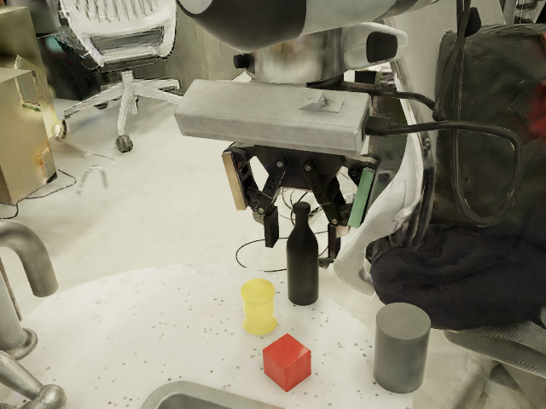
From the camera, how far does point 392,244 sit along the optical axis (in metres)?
0.751

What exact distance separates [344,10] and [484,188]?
1.453 ft

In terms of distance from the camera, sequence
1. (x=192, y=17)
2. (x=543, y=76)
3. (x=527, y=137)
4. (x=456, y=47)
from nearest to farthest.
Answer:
1. (x=192, y=17)
2. (x=456, y=47)
3. (x=527, y=137)
4. (x=543, y=76)

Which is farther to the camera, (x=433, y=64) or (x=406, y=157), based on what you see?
(x=433, y=64)

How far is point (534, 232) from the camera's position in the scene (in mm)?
667

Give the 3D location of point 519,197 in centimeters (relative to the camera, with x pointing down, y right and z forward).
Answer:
(-0.9, 29.6, 65.1)

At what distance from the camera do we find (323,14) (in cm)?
28.4

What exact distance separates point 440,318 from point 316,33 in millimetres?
436

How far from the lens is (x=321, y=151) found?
0.361m

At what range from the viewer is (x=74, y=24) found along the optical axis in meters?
2.154

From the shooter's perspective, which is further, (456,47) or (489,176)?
(489,176)

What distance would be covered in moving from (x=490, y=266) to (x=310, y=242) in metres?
0.286

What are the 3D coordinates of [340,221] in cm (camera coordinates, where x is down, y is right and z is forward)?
(1.5, 6.0, 48.1)

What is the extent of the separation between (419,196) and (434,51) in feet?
0.758

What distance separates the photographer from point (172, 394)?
1.485 ft

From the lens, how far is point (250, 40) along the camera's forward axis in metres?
0.278

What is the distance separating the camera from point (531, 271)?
65.3 cm

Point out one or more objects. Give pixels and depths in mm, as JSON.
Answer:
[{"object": "tap spout", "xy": [35, 252], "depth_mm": 369}, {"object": "red block", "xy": [277, 364], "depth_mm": 444}, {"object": "black bottle", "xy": [305, 291], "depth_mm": 535}, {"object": "grey cylinder", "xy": [412, 337], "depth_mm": 415}, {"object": "yellow cylinder", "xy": [263, 292], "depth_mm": 494}, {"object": "chair", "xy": [95, 39], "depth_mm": 2222}]
